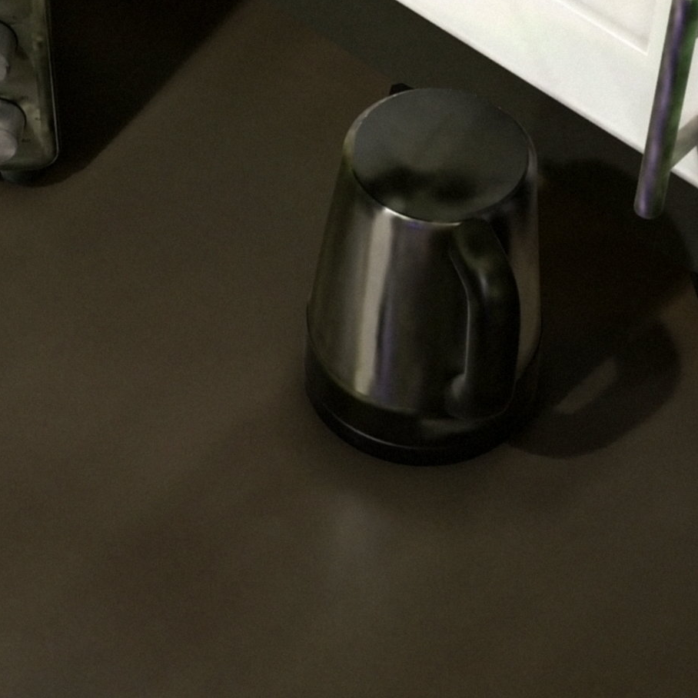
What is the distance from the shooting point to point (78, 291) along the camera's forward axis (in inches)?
66.54

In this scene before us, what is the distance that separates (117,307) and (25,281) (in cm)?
6.0

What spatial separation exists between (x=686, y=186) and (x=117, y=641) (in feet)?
1.459

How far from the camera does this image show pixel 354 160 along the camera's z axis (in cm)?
150.1

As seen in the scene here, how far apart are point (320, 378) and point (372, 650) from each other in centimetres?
17.0

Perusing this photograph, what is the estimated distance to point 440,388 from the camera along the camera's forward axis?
5.142 ft

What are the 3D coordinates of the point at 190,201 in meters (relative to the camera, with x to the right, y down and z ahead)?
(-0.100, -0.093, 1.739)

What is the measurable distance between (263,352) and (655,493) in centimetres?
25.1

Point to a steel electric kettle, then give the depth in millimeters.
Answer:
(404,430), 1594 millimeters

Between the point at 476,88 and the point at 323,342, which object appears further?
the point at 476,88

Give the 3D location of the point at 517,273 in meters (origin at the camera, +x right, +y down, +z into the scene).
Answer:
(0.094, -0.042, 1.533)

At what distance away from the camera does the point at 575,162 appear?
173.1 cm

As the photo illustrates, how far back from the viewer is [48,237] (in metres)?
1.716

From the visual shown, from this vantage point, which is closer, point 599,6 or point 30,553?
point 599,6

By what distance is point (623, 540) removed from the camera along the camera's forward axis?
159.2cm

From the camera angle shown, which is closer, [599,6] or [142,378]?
[599,6]

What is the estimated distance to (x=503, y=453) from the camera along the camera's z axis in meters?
1.627

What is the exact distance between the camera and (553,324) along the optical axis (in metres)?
1.689
